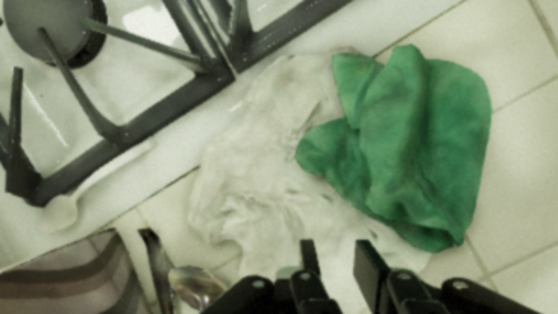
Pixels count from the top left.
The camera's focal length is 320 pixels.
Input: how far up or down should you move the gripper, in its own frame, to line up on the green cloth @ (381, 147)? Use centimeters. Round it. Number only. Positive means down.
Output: -5
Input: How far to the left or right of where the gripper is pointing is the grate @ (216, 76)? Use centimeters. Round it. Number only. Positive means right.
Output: -8
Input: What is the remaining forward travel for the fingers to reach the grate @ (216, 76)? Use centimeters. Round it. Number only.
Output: 11
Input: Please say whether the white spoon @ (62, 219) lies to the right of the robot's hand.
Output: no
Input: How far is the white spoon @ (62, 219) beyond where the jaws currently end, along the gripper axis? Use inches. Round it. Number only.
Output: 5
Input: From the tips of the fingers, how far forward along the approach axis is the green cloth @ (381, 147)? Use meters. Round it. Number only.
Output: 0.04
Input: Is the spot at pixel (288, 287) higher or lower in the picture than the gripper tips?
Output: lower
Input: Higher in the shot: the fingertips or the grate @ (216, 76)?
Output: the grate @ (216, 76)
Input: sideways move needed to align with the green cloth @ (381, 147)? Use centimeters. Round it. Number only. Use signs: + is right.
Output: +3
